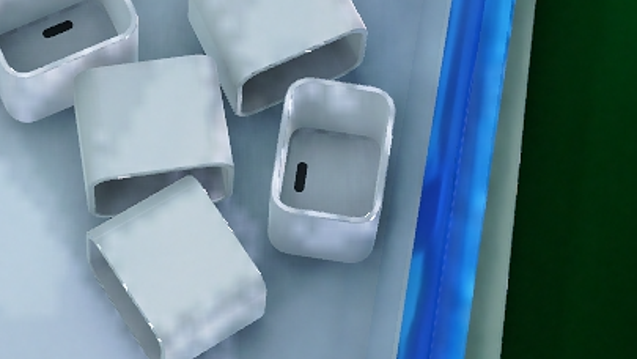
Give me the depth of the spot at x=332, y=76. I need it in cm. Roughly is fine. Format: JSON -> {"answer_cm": 94}
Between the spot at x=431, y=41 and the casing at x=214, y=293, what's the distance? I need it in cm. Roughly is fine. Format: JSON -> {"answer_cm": 10}
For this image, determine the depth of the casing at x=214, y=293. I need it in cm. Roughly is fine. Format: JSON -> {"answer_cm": 89}
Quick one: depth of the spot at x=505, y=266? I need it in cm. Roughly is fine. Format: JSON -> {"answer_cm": 93}
